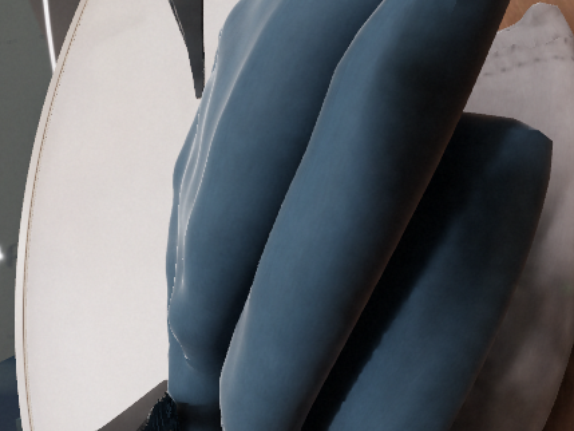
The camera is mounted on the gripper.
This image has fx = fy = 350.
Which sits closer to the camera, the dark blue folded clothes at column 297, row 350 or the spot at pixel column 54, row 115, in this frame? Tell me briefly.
The dark blue folded clothes at column 297, row 350 is closer to the camera.

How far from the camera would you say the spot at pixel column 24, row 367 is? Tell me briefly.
349 mm from the camera.

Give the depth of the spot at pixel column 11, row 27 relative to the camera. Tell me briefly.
Looks like 521 mm.

